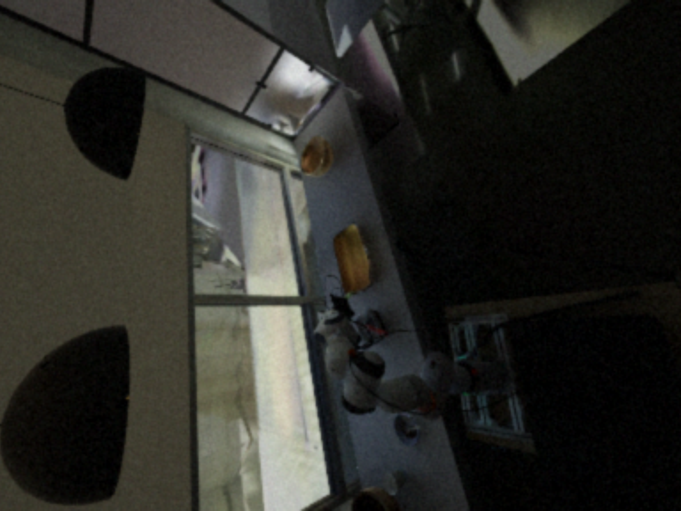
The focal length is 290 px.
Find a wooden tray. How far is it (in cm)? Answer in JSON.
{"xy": [359, 274], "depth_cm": 187.4}
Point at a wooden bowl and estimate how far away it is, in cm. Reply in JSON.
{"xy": [313, 162], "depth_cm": 232.1}
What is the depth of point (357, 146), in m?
2.031
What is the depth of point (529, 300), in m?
1.247
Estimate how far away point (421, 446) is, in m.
1.451
